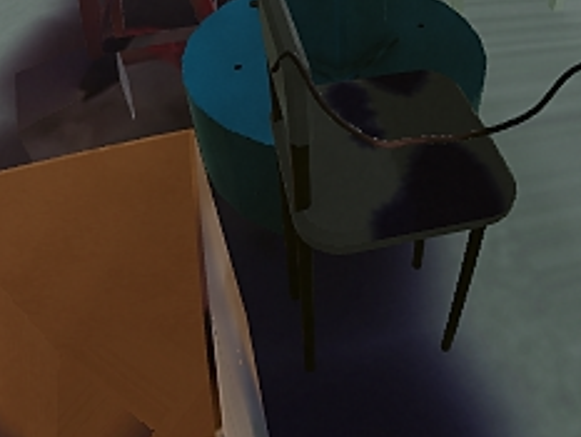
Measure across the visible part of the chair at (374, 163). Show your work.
True size ≈ 24.9 cm
Opposite edges: (279, 174), (498, 149)
Apparent size = √((498 − 279)² + (174 − 149)²) = 220 px
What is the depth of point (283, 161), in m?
0.624
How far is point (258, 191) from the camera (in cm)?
94.8
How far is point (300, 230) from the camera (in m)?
0.567
